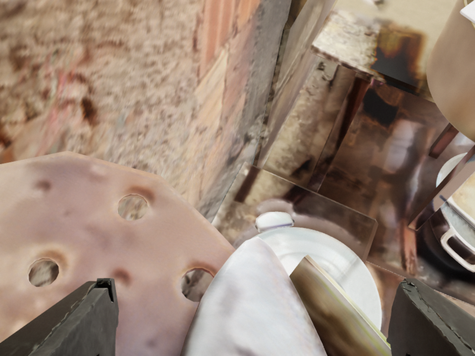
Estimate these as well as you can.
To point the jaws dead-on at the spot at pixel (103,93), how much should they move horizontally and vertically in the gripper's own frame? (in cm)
The alignment correction needed for the spot at pixel (103,93) in the gripper's own frame is 12.3 cm left and 8.0 cm down.

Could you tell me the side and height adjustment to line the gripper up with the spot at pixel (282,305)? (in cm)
To aim the arm at the spot at pixel (282,305), jog it 0.7 cm right and 0.9 cm down.

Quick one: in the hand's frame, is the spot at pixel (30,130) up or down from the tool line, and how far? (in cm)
The gripper's vertical error to the spot at pixel (30,130), expressed in its own frame, is 7.1 cm down.

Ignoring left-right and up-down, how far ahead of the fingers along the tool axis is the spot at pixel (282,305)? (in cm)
Along where the gripper points, the separation between its tips and the spot at pixel (282,305) is 0.9 cm.

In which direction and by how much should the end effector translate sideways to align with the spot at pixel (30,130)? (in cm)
To be in line with the spot at pixel (30,130), the fingertips should slide 14.6 cm left.

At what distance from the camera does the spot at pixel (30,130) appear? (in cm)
The depth at the spot at pixel (30,130) is 33.2 cm.

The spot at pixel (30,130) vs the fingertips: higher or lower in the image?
In the image, the spot at pixel (30,130) appears higher than the fingertips.

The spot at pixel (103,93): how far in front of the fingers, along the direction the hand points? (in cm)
Counting only the direction the gripper points, the spot at pixel (103,93) is ahead of the jaw tips by 31.9 cm.

